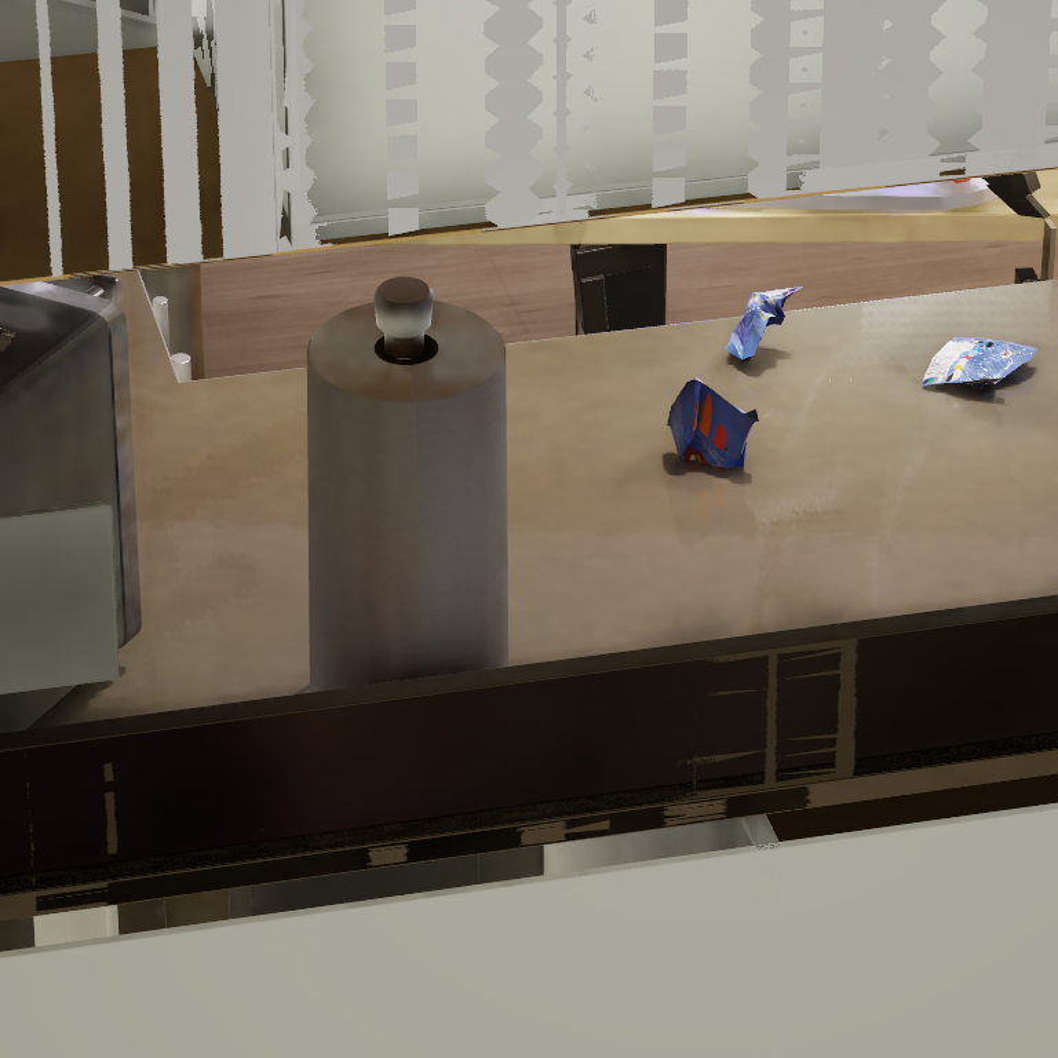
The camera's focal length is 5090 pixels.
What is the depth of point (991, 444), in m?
3.703
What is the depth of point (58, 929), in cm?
429.5
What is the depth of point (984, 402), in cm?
375.5
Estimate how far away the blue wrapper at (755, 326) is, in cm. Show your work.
True size ~ 6.0 cm
Opposite edges: (738, 357), (777, 289)
Size in pixels = sqrt((777 - 738)**2 + (357 - 289)**2) = 78 px
Distance = focal length * true size / size in pixels = 5090 * 6.0 / 78 = 391.5 cm
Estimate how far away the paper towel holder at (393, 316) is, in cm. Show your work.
True size ~ 3.4 cm
Opposite edges: (376, 320), (431, 320)
Size in pixels = 431 - 376 = 55 px
Distance = focal length * true size / size in pixels = 5090 * 3.4 / 55 = 314.7 cm
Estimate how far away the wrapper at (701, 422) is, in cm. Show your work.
True size ~ 6.2 cm
Opposite edges: (669, 412), (746, 438)
Size in pixels = sqrt((746 - 669)**2 + (438 - 412)**2) = 81 px
Distance = focal length * true size / size in pixels = 5090 * 6.2 / 81 = 389.6 cm
